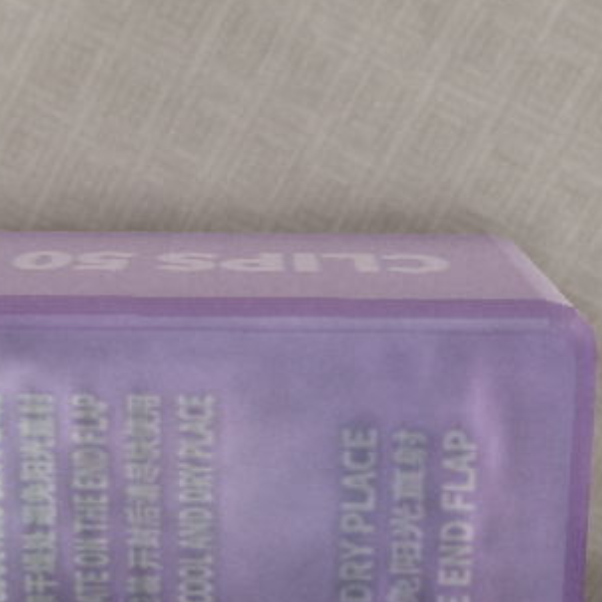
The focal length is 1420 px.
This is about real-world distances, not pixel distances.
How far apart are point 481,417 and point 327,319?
0.65 inches

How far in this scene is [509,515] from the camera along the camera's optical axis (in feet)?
0.431

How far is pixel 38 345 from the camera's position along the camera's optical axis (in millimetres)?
126

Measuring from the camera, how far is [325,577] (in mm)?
132

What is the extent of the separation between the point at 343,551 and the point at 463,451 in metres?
0.014

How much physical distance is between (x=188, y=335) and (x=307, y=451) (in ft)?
0.050

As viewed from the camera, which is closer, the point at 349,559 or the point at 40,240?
the point at 349,559

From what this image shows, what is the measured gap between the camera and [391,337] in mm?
127

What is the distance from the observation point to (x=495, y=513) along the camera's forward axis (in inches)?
5.16

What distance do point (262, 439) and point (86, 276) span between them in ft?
0.077

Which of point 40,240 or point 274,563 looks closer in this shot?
point 274,563

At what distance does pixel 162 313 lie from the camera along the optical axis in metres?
0.126

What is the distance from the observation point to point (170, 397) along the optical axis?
128 millimetres

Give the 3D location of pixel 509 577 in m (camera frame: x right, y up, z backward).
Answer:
(0.019, -0.025, -0.133)

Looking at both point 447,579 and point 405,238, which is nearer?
point 447,579

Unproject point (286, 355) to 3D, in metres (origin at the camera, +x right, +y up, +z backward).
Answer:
(-0.001, -0.005, -0.127)

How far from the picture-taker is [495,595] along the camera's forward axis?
133 millimetres

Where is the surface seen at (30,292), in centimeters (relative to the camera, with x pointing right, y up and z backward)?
(-2.5, 0.1, -12.9)

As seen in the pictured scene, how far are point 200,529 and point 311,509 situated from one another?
0.010 metres

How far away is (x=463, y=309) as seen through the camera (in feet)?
0.419
